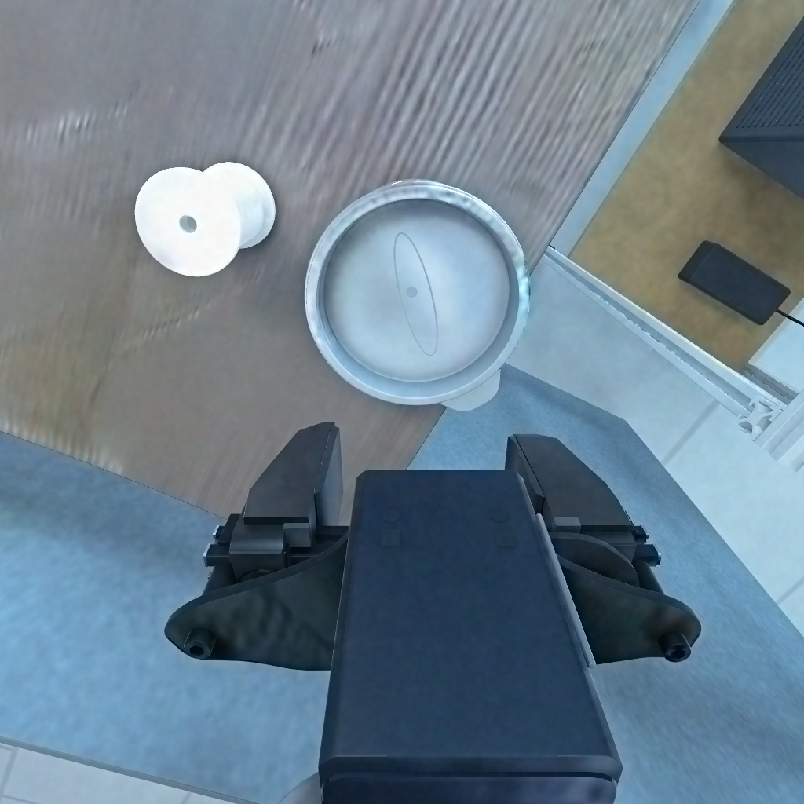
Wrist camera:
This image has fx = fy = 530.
The surface at x=7, y=81 — how much sideways and how much up or down to line up?

14.1 cm left, then 10.5 cm up

Along the gripper's pointing direction, how far is the fingertip plane from the white spool?

2.4 cm

Could you tell me how far to the left or right the surface at x=590, y=37 is from the fingers?

5.7 cm right

Lining up with the white spool — what's the left/right and up/down move for the gripper?

7.1 cm left, then 6.2 cm up

From the tips of the fingers, how far is it to the surface at x=393, y=117?

12.1 cm

Along the viewing direction, how far away is the surface at x=590, y=37?

17.9 cm

